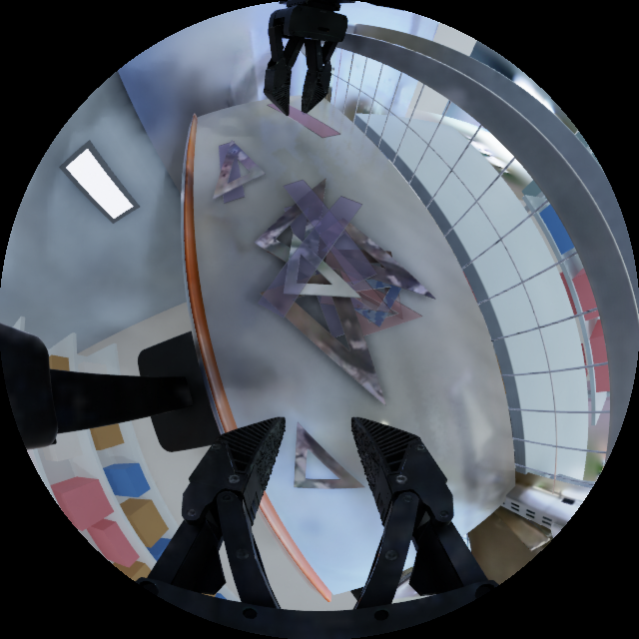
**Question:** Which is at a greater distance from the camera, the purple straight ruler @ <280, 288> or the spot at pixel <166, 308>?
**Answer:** The spot at pixel <166, 308>

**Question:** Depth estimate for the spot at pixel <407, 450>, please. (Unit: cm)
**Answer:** 9 cm

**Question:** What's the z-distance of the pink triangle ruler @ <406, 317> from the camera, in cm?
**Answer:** 21 cm

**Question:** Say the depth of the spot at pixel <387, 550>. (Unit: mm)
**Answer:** 36 mm

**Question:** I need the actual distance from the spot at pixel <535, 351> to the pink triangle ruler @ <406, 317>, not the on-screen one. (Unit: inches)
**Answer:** 10 in

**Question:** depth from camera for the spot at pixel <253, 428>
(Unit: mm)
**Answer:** 114 mm

